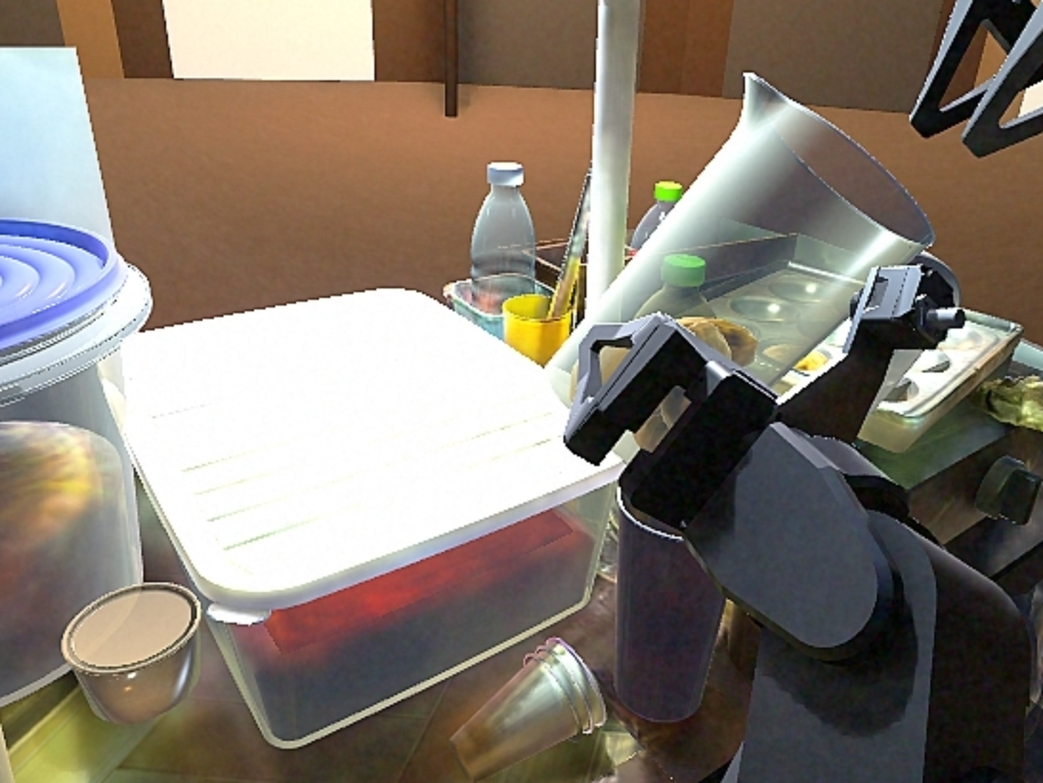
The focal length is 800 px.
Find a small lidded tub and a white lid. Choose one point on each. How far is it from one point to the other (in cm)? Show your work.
Small lidded tub: pixel (132, 627), depth ≈ 49.4 cm
White lid: pixel (318, 461), depth ≈ 51.7 cm
Difference across the image ≈ 14.7 cm
Depth difference = 51.7 - 49.4 = 2.3 cm
Distance = √(difference across the image² + depth difference²) = √(14.7² + 2.3²) = 14.9 cm
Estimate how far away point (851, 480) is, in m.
0.27
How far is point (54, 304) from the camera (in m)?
0.43
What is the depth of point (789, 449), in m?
0.27
